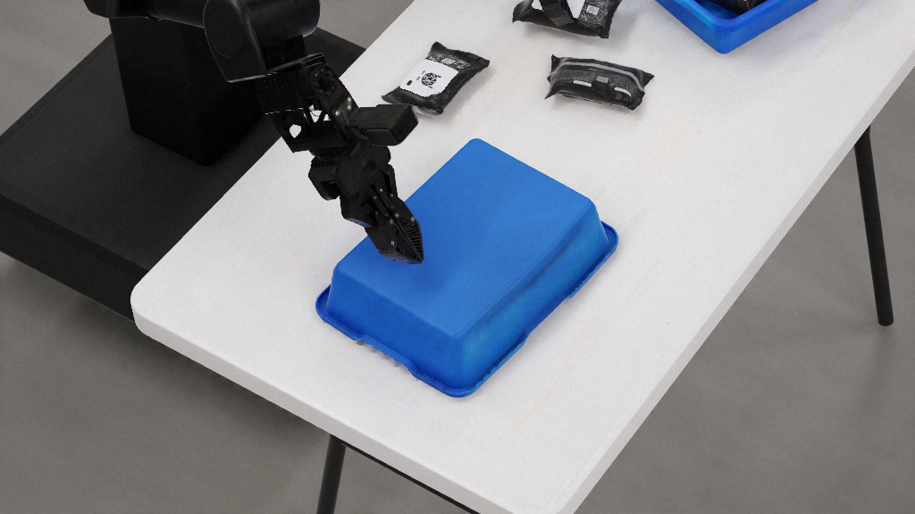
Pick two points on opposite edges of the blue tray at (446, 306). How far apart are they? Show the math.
Physical size: about 30.0 cm
Edges: (381, 352), (556, 180)
Apparent size = sqrt((556 - 381)^2 + (352 - 180)^2) = 245 px
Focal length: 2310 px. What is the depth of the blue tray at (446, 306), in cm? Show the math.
Depth = focal length * physical size / apparent size = 2310 * 30.0 / 245 = 282.9 cm
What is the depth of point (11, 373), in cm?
371.2
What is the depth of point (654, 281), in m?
2.787
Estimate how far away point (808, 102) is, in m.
2.974
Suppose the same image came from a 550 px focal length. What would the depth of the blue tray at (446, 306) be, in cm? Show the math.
Depth = focal length * physical size / apparent size = 550 * 30.0 / 245 = 67.3 cm
